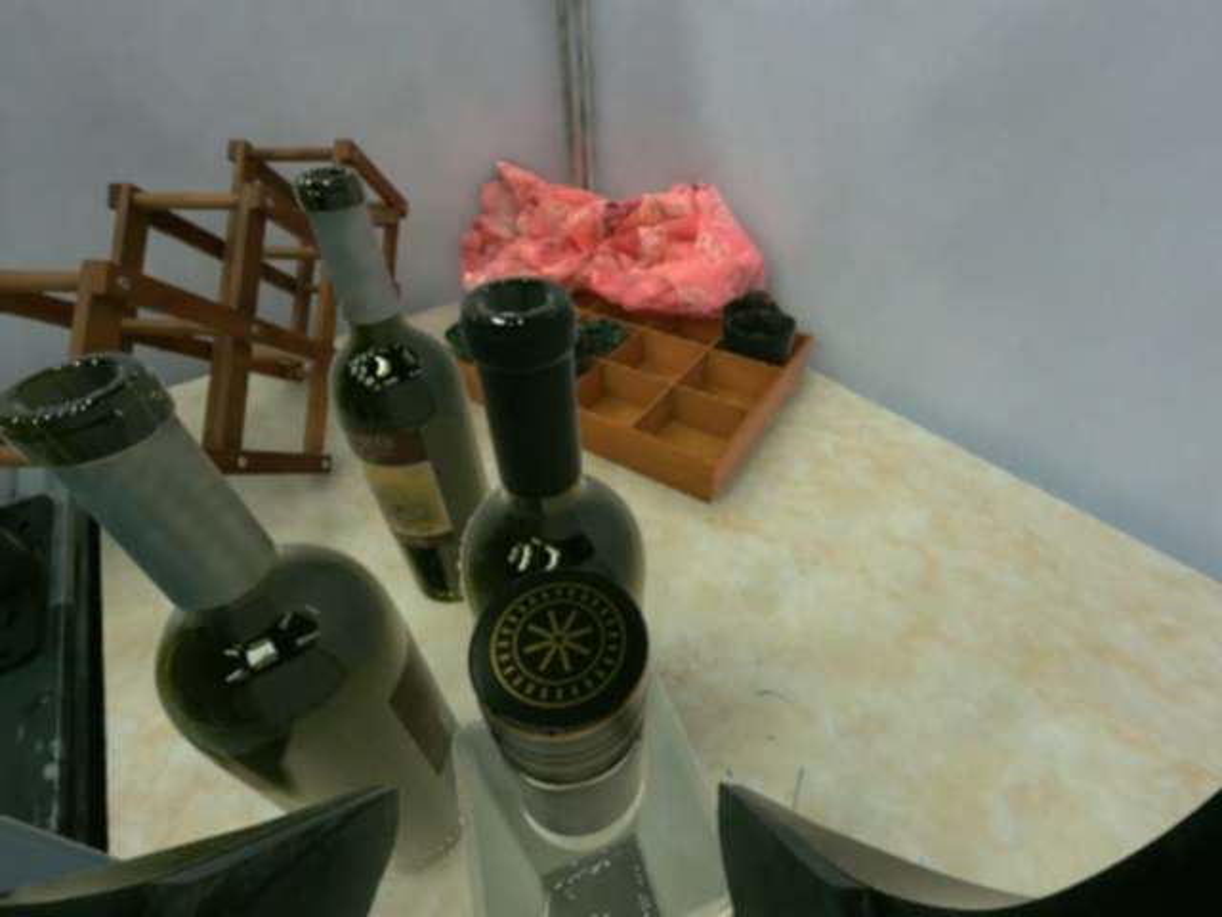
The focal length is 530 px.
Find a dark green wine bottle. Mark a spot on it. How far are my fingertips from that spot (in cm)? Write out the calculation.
Where the fingertips would meet: pixel (560, 762), depth ≈ 11.4 cm
Dark green wine bottle: pixel (426, 455), depth ≈ 30.9 cm
Ahead = object depth - fingertip depth = 30.9 - 11.4 = 19.5 cm
Right of the fingertips ≈ -9.6 cm
Down from the fingertips ≈ -6.7 cm
Distance = √(ahead² + right² + down²) = √(19.5² + (-9.6)² + (-6.7)²) = 22.7 cm
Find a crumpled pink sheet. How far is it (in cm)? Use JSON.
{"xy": [674, 247], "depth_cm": 61.8}
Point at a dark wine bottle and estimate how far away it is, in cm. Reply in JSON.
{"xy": [537, 526], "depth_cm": 17.8}
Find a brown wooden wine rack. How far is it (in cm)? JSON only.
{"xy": [109, 333], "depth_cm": 31.5}
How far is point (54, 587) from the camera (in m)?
0.42
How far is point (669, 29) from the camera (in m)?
0.64
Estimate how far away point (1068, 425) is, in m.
0.47
